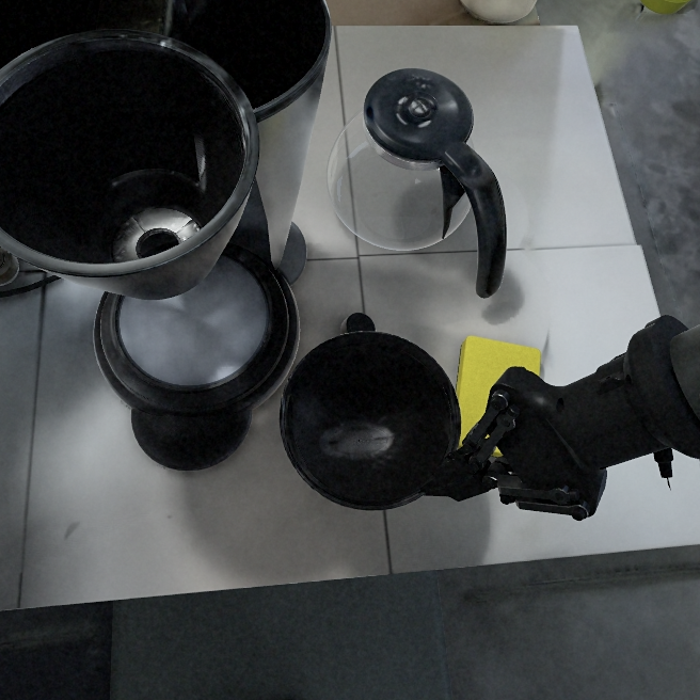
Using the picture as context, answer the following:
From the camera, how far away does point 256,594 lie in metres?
1.026

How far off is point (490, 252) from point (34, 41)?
0.378m

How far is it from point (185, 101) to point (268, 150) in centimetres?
5.7

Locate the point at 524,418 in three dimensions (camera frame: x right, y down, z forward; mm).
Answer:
(99, 39, 336)

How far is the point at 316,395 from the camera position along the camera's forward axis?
0.474m

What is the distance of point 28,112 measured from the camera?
0.329 m

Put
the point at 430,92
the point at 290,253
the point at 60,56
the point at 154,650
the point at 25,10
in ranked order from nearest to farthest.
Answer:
the point at 60,56 → the point at 25,10 → the point at 430,92 → the point at 290,253 → the point at 154,650

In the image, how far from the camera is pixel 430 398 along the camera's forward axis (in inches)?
18.36

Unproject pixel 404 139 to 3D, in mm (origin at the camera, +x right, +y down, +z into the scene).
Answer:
(46, -178, 501)

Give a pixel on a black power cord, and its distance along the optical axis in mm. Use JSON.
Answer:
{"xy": [8, 293], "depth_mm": 558}

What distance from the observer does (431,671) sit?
101.1cm

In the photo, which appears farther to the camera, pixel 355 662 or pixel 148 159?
pixel 355 662

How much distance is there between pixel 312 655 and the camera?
1.003 metres

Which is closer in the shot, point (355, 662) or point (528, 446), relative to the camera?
point (528, 446)

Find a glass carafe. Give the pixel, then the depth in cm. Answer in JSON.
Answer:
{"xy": [428, 164], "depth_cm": 51.1}

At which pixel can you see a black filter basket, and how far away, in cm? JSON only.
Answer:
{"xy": [397, 422], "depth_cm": 50.3}

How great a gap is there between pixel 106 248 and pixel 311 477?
20.8cm

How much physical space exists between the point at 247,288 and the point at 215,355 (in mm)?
71

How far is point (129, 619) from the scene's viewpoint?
0.998 m

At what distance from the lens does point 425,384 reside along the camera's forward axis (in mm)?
467
